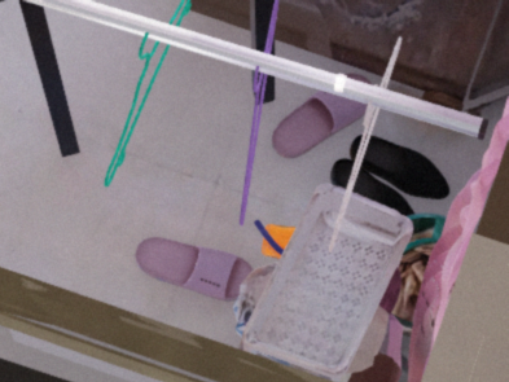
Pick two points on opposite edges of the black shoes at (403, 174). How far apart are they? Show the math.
True size: about 9.3 cm
Edge pixels: (397, 188), (416, 151)
Size in pixels = sqrt((416 - 397)^2 + (188 - 151)^2) = 42 px
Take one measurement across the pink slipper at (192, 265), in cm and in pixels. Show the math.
True size: about 10.0 cm
Edge pixels: (185, 288), (199, 246)
Size in pixels = sqrt((199 - 185)^2 + (288 - 246)^2) = 44 px
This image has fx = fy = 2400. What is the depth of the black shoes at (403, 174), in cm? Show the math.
Distance from the camera = focal length * true size / size in pixels = 2400 * 9.3 / 42 = 531.4 cm
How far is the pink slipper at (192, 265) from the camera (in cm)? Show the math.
Distance from the camera = focal length * true size / size in pixels = 2400 * 10.0 / 44 = 545.5 cm
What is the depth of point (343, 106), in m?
5.401
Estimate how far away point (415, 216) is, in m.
5.190
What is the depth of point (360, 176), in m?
5.390
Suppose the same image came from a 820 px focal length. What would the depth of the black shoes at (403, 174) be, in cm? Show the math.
Distance from the camera = focal length * true size / size in pixels = 820 * 9.3 / 42 = 181.6 cm
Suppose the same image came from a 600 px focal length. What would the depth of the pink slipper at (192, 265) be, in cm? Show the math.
Distance from the camera = focal length * true size / size in pixels = 600 * 10.0 / 44 = 136.4 cm
